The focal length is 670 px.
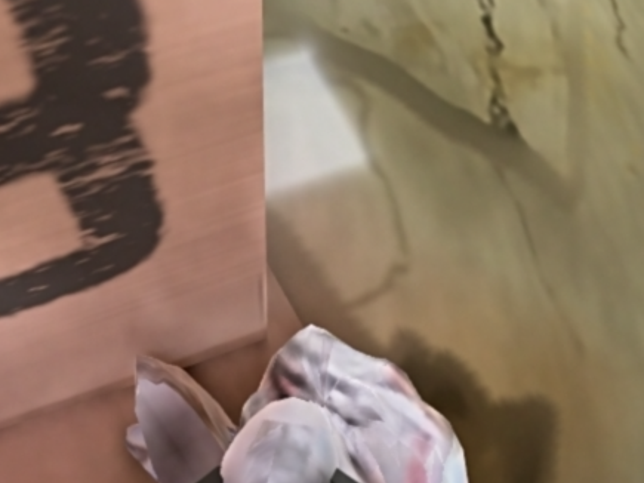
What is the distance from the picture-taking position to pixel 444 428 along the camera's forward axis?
7.68 inches

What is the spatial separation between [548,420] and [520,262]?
0.086 metres

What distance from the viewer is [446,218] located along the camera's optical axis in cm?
35.9

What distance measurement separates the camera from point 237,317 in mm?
266

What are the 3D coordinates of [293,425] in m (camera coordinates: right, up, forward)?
(-0.006, -0.039, 0.138)

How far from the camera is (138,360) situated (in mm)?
231

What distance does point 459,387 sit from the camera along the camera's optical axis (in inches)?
12.40

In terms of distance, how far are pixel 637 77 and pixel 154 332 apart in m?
0.372

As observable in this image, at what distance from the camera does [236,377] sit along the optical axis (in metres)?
0.290

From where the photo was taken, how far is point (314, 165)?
0.368 metres

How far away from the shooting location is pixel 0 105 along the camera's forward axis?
0.401 feet

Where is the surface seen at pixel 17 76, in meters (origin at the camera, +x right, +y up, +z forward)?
(-0.059, 0.032, 0.118)

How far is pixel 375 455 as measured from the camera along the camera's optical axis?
0.184 metres

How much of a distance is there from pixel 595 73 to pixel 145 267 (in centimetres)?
35.3

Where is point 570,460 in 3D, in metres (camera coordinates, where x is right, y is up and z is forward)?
(0.124, -0.107, 0.301)

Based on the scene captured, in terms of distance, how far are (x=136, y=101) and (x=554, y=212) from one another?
0.941ft

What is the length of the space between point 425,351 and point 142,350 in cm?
14.0
